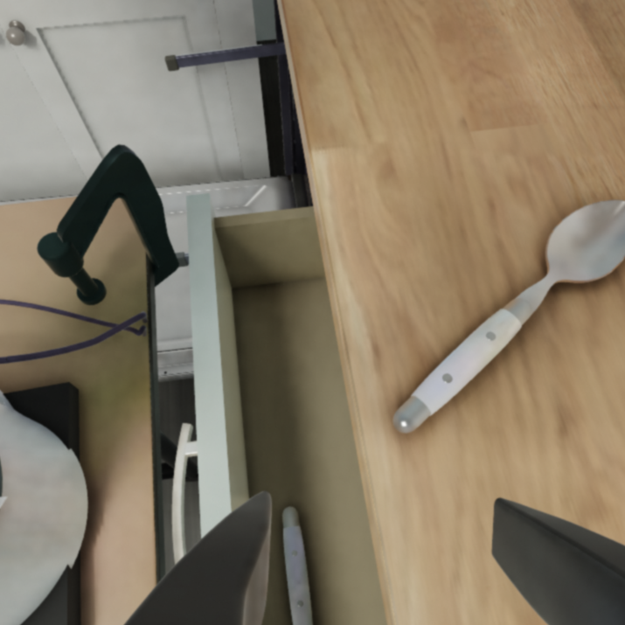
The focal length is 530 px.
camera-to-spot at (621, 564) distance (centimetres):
10
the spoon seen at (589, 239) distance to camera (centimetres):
28
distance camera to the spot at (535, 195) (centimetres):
30
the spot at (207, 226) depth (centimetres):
39
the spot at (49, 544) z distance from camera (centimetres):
31
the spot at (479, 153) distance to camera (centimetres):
31
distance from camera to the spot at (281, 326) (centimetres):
48
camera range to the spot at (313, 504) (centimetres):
41
